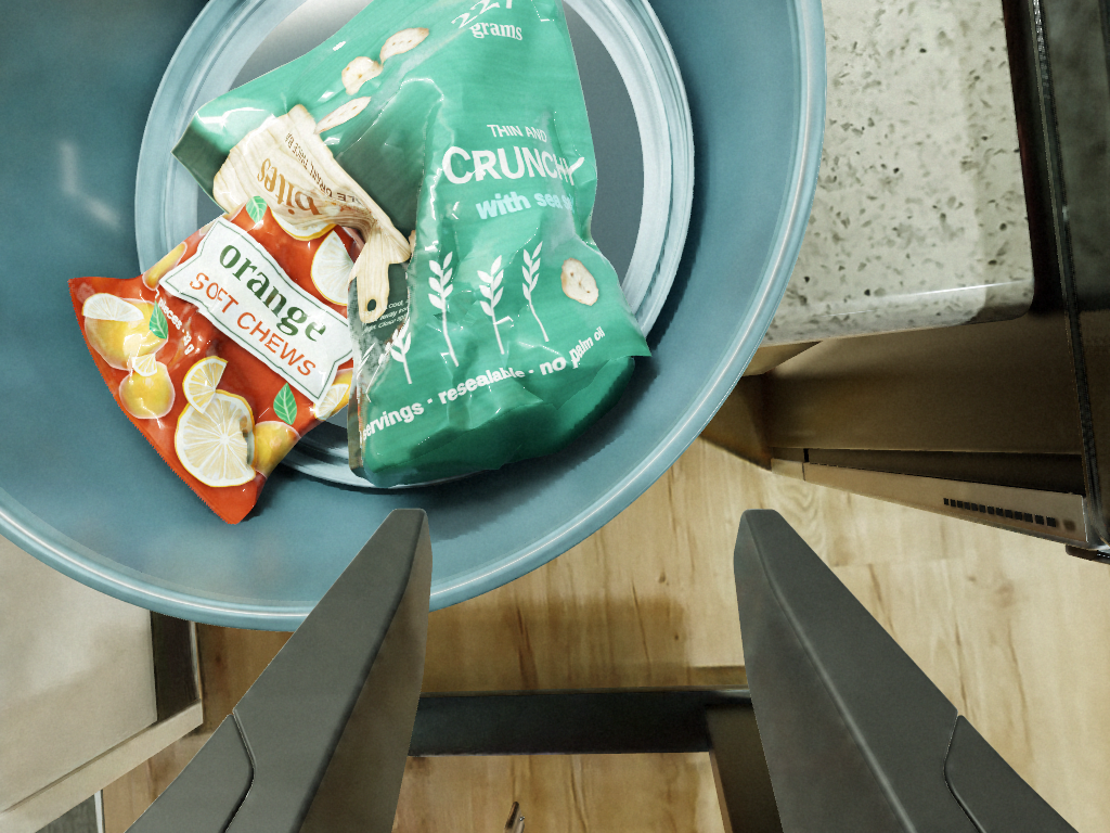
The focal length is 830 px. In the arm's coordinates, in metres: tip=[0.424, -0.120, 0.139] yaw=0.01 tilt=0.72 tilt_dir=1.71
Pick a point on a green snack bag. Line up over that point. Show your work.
Green snack bag: at (488, 331)
Going straight down, the gripper lands at: (614, 485)
Error right in the image ~ -0.038 m
Error up in the image ~ 0.044 m
Image right, in the arm's axes = (cos(yaw), sin(yaw)) = (cos(0.01), sin(0.01)) = (1.000, 0.010)
Image up, in the arm's axes = (-sin(yaw), cos(yaw)) = (-0.010, 1.000)
Move = error right * image right + error up * image up = -0.038 * (1.000, 0.010) + 0.044 * (-0.010, 1.000) = (-0.038, 0.044) m
New position = tip + move = (0.424, -0.120) + (-0.038, 0.044) = (0.386, -0.076) m
Distance to move = sqrt((-0.038)**2 + 0.044**2) = 0.058 m
Already lined up (within 0.02 m)? 0.058 >= 0.02, so no
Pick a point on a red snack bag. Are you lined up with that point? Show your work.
Red snack bag: at (241, 384)
Going straight down, the gripper lands at: (614, 485)
Error right in the image ~ -0.135 m
Error up in the image ~ 0.031 m
Image right, in the arm's axes = (cos(yaw), sin(yaw)) = (cos(0.01), sin(0.01)) = (1.000, 0.010)
Image up, in the arm's axes = (-sin(yaw), cos(yaw)) = (-0.010, 1.000)
Move = error right * image right + error up * image up = -0.135 * (1.000, 0.010) + 0.031 * (-0.010, 1.000) = (-0.135, 0.030) m
New position = tip + move = (0.424, -0.120) + (-0.135, 0.030) = (0.289, -0.090) m
Distance to move = sqrt((-0.135)**2 + 0.030**2) = 0.138 m
Lined up (within 0.02 m)? 0.138 >= 0.02, so no
